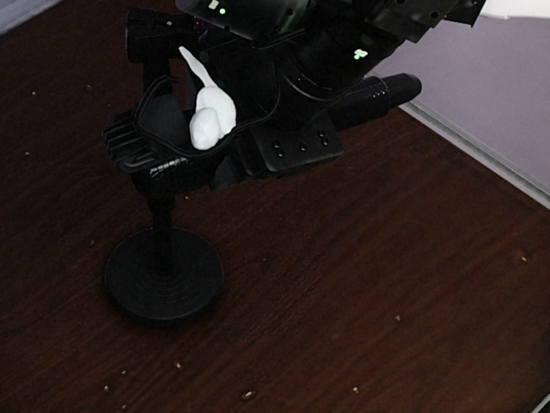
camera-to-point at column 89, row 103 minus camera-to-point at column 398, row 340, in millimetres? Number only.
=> 175
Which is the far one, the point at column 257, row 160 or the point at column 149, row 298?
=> point at column 149, row 298
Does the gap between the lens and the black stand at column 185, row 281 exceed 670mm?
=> Yes.
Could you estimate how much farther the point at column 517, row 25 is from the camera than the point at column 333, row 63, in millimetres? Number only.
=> 498
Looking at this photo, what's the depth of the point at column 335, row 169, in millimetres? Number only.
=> 1194
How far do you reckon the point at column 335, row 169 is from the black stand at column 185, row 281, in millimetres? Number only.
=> 219
